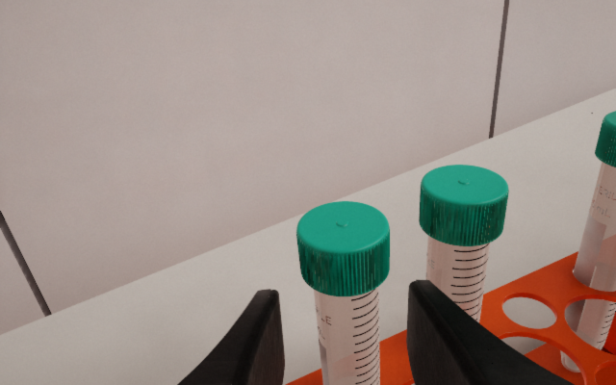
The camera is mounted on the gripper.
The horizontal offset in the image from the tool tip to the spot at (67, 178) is 16 centimeters left.
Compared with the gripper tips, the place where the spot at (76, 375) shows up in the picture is lower.
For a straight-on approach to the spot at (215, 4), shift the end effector 7 centimeters left and 8 centimeters up.
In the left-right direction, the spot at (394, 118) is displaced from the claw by 6 centimeters right.
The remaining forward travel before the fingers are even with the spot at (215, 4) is 20 centimeters.
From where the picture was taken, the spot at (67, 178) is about 27 centimeters away.
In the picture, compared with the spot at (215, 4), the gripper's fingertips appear lower.
